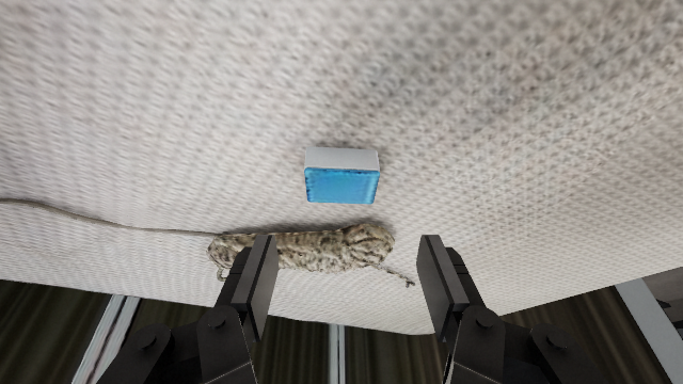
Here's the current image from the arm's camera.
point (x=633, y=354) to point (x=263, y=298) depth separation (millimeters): 623
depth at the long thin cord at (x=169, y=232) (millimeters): 249
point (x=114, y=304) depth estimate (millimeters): 484
